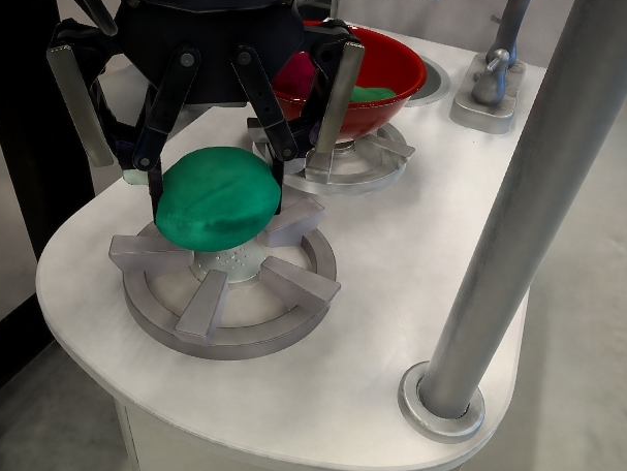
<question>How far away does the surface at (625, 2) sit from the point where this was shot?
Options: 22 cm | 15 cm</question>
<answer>15 cm</answer>
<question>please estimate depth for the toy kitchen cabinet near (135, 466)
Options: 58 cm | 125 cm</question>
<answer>58 cm</answer>
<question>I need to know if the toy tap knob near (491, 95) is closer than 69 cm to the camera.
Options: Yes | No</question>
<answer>Yes</answer>
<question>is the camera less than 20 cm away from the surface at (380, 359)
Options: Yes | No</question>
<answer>No</answer>
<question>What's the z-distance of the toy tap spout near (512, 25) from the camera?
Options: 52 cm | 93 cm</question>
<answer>52 cm</answer>
